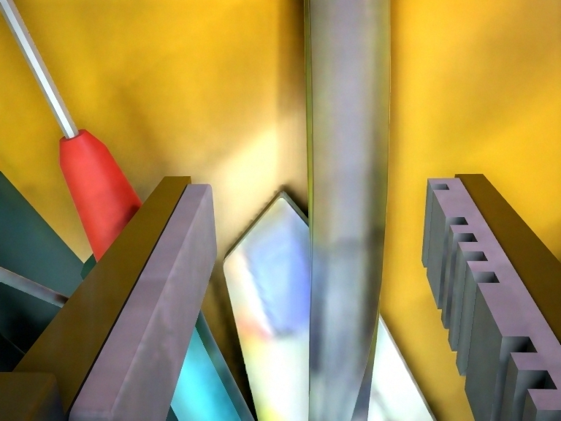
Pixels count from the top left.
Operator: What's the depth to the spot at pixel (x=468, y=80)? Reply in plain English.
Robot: Looking through the camera, the spot at pixel (x=468, y=80) is about 91 millimetres away.
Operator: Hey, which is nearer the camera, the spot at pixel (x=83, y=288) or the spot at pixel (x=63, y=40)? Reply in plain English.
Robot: In the comparison between the spot at pixel (x=83, y=288) and the spot at pixel (x=63, y=40), the closer to the camera is the spot at pixel (x=83, y=288).
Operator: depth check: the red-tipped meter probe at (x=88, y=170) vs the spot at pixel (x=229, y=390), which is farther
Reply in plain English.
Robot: Comparing the spot at pixel (x=229, y=390) and the red-tipped meter probe at (x=88, y=170), the more distant object is the spot at pixel (x=229, y=390).
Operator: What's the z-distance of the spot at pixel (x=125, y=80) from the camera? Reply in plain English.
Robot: The distance between the lens and the spot at pixel (x=125, y=80) is 94 millimetres.
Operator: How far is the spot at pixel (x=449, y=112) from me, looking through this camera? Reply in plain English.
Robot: The depth of the spot at pixel (x=449, y=112) is 93 millimetres.
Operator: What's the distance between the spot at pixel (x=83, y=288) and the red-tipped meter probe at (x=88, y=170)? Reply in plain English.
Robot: Measured in 3D, the distance from the spot at pixel (x=83, y=288) to the red-tipped meter probe at (x=88, y=170) is 32 millimetres.
